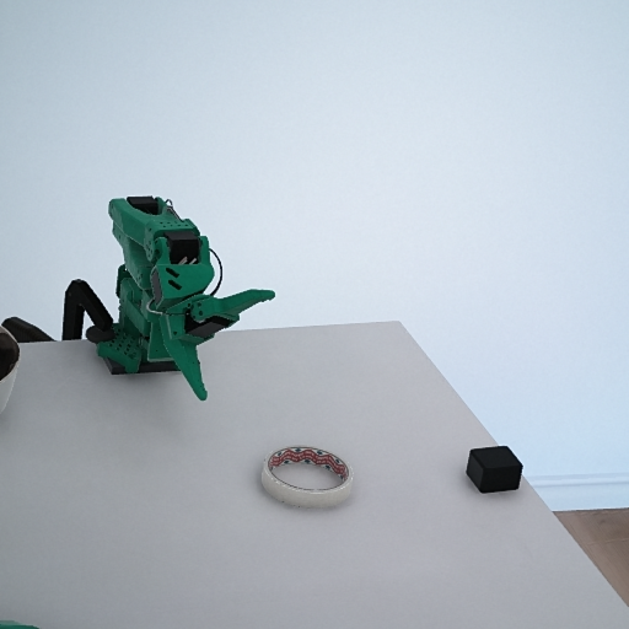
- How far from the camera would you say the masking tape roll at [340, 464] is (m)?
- 2.23 meters
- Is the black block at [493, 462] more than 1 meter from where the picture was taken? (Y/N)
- Y
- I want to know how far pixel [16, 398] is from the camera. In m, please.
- 2.29 meters
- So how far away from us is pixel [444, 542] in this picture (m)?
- 2.16 meters
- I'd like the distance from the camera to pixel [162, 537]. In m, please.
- 2.10 meters
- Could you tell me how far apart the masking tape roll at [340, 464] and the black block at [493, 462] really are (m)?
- 0.16 meters
